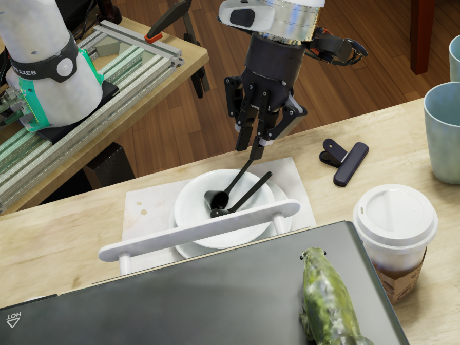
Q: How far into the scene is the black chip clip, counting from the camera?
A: 846 mm
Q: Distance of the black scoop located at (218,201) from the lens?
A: 823 mm
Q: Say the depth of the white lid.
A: 631 mm
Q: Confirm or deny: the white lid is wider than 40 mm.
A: Yes
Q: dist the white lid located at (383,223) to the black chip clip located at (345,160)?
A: 221 mm
